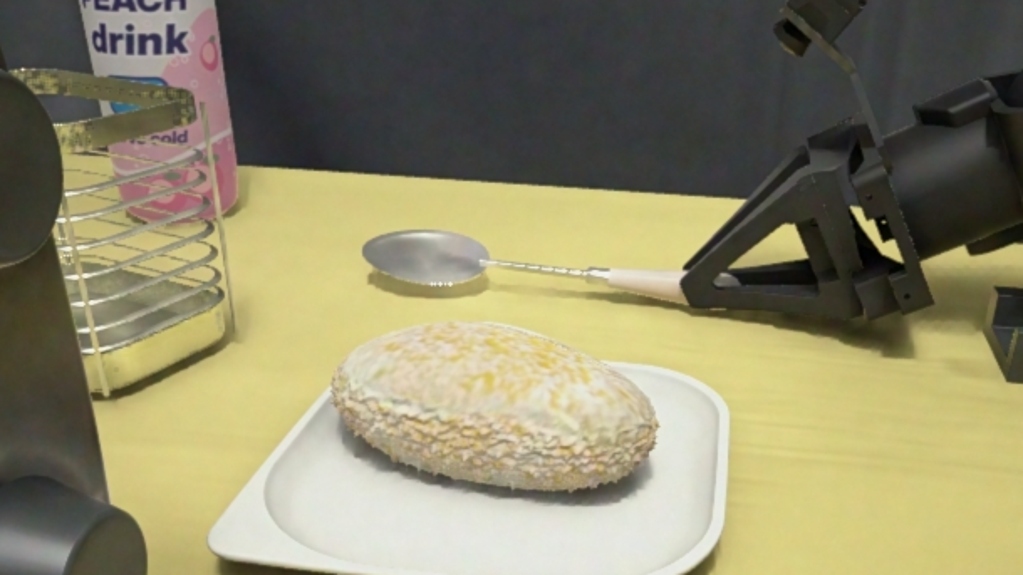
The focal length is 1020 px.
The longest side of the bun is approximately 11 cm.
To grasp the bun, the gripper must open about 5 cm.
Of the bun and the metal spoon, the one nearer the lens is the bun.
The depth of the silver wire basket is 39 cm.
